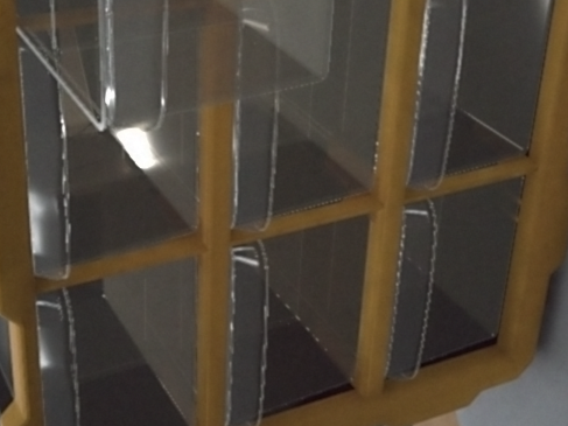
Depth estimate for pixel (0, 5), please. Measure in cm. 40.1cm
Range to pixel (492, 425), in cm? 73.1cm
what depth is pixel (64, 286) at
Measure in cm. 48.4cm
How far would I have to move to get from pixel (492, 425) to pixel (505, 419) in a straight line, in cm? 1.6cm
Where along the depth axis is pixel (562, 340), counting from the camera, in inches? 25.6in
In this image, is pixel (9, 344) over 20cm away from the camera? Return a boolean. true
